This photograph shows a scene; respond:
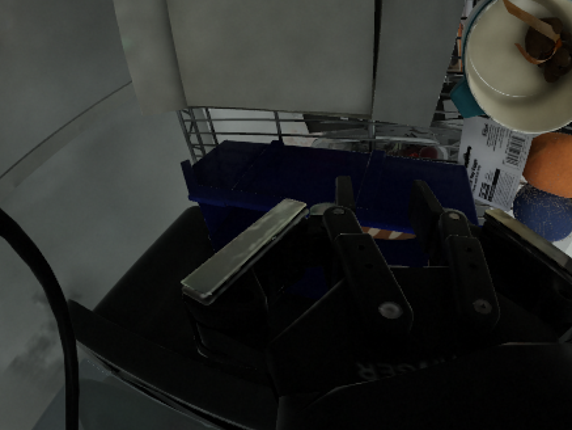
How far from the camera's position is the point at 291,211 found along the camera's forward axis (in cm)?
11.7

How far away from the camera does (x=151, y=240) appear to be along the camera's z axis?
1171 mm

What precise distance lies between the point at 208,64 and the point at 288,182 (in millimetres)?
148

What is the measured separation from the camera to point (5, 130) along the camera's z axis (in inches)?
23.53

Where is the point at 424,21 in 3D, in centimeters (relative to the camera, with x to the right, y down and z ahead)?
(6.7, -9.4, 12.9)

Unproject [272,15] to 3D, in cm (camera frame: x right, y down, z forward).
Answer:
(-1.0, -11.5, 16.4)

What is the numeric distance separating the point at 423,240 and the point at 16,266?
96.5 centimetres

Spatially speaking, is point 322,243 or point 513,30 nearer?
point 322,243

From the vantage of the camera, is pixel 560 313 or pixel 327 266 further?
pixel 327 266

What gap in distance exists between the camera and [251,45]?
0.603 feet

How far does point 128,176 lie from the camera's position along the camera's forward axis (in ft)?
3.396

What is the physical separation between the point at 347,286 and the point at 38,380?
1.105 metres

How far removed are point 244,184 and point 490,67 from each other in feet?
0.886

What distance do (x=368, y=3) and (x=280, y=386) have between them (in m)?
0.172

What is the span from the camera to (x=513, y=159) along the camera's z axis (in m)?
0.268

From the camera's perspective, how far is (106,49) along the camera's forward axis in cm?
83.7

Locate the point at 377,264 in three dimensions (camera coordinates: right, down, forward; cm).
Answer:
(2.6, 1.4, 9.0)

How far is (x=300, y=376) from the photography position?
0.216 ft

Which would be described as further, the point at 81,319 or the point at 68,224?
the point at 68,224

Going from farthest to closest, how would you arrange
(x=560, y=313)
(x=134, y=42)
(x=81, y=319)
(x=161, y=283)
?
(x=161, y=283) → (x=81, y=319) → (x=134, y=42) → (x=560, y=313)

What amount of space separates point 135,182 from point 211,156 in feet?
2.675

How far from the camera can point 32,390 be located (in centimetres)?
67.8

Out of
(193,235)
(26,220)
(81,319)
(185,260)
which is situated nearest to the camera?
(81,319)
